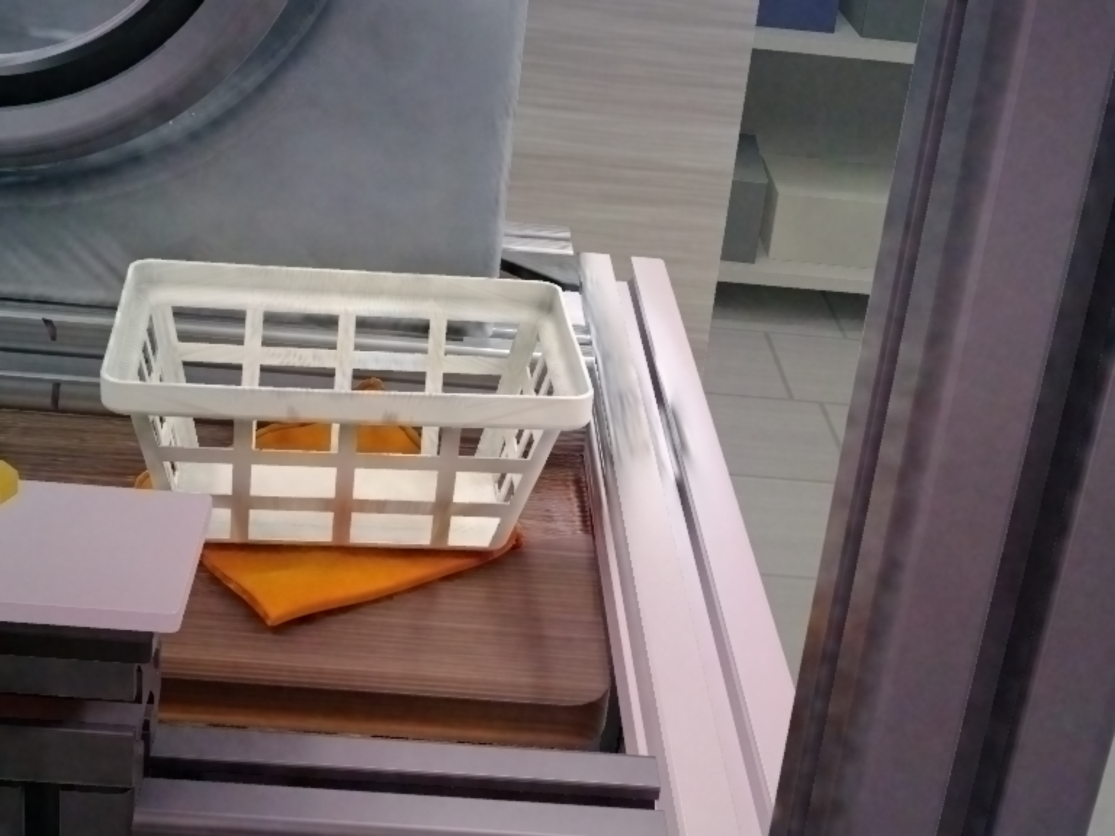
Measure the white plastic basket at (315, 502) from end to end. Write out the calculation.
Real size: about 14.4 cm
Edges: (101, 396), (587, 423)
Size in the image = sqrt((587 - 101)^2 + (423 - 396)^2) = 487 px
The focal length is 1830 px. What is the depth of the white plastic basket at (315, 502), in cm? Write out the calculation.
Depth = focal length * real size / size in the image = 1830 * 14.4 / 487 = 54.1 cm
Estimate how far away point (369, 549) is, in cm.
59.3
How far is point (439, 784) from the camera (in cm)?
43.5
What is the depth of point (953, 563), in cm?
25.1
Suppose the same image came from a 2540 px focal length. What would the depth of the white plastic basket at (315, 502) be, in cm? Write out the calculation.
Depth = focal length * real size / size in the image = 2540 * 14.4 / 487 = 75.1 cm
